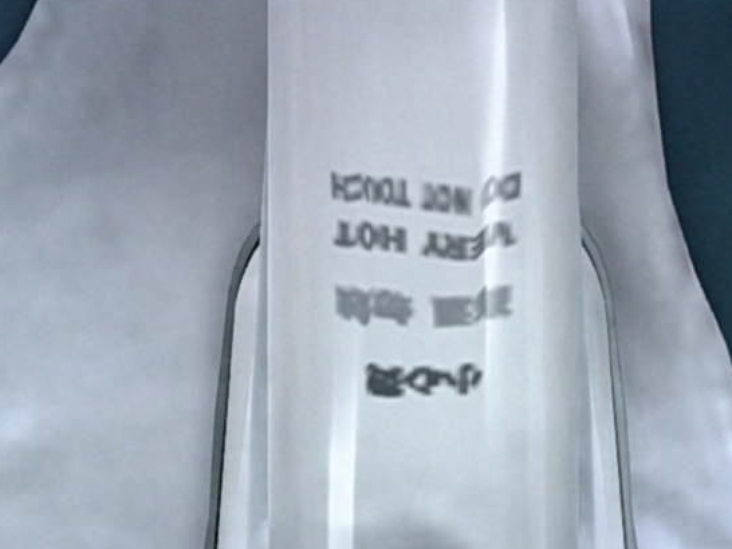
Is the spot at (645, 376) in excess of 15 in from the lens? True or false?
False.
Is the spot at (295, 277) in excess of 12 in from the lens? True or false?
False.
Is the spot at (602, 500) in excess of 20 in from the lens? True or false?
False.
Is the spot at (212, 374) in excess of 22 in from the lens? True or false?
False.
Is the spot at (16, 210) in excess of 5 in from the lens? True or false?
True.
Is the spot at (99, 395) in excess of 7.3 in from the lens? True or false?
True.
